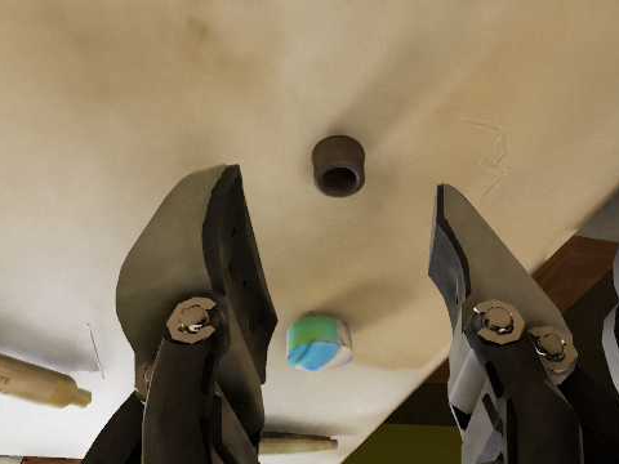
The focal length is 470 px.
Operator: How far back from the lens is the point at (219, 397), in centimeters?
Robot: 7.5
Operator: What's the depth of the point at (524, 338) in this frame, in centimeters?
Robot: 7.9
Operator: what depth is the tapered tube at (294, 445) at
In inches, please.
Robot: 13.0
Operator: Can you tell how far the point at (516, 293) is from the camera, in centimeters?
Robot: 9.3
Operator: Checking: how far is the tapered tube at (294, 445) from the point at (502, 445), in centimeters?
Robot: 29.1
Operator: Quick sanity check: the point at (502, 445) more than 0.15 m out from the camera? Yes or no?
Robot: No.
